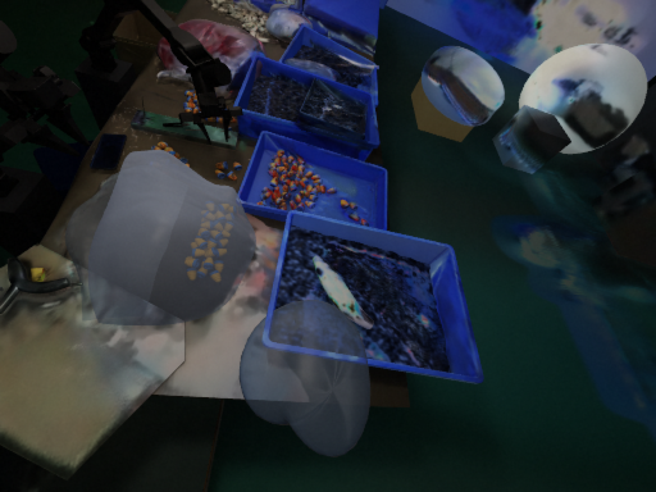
estimated depth of the blue tray at (360, 188): 1128 millimeters
depth of the blue bin at (452, 310): 871 millimeters
direct distance the blue bin at (452, 310)–the blue tray at (360, 188): 558 millimeters
the beige board at (60, 358) z distance from camera: 595 millimeters
lens-to-large translucent plastic bag at (154, 224) distance: 614 millimeters
distance from camera to pixel (232, 313): 745 millimeters
pixel (13, 469) depth (from camera): 741 millimeters
depth margin pixel (342, 10) over pixel (376, 475): 462 millimeters
